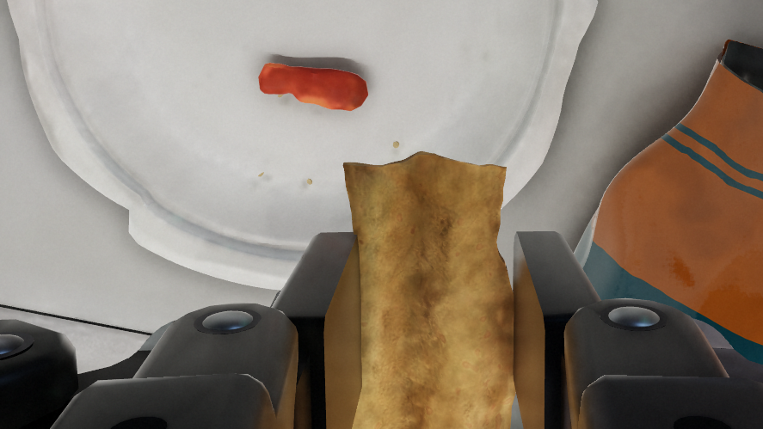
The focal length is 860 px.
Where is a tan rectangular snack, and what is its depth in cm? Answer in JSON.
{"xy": [412, 421], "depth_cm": 12.5}
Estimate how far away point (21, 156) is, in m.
0.238
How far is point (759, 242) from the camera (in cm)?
17.4
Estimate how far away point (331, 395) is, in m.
0.090
